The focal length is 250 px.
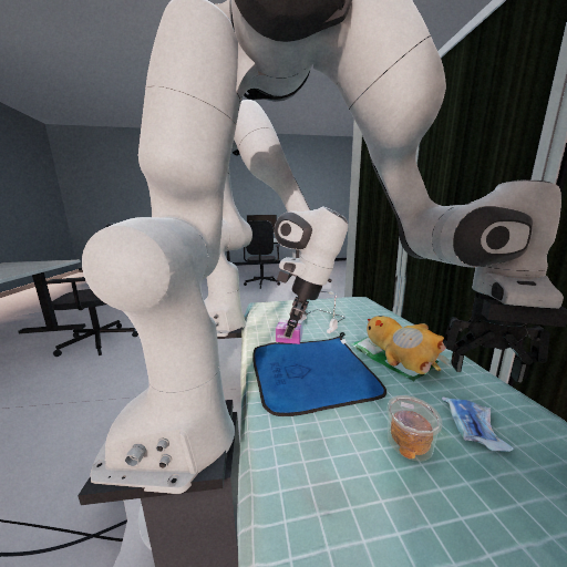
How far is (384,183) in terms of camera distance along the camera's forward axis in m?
0.433

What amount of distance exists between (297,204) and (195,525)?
2.383 feet

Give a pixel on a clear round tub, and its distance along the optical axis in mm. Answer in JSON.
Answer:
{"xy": [415, 452], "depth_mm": 406}

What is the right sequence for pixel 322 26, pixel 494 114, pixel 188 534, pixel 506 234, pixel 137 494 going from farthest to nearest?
pixel 494 114 → pixel 188 534 → pixel 137 494 → pixel 506 234 → pixel 322 26

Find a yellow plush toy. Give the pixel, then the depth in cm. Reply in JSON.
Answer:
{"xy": [414, 353], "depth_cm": 61.2}

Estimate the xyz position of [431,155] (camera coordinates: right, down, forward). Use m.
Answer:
(0.665, -0.576, 1.107)

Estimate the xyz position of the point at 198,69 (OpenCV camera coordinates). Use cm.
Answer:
(-9.1, -23.0, 26.4)

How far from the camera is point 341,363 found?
68.1cm

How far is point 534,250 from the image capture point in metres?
0.367

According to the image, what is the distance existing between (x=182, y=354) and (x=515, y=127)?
1.097 metres

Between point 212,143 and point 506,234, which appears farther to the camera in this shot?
point 506,234

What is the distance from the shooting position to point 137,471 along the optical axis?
1.250ft

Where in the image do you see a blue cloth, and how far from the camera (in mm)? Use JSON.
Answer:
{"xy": [279, 363], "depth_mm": 686}

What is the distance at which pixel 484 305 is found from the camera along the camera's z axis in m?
0.390

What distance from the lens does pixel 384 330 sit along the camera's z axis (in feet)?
2.247

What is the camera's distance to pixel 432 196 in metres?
1.110

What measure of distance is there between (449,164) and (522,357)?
34.82 inches

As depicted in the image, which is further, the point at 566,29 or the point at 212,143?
the point at 566,29

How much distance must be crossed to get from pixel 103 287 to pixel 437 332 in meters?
1.250

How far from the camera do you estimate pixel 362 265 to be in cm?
172.8
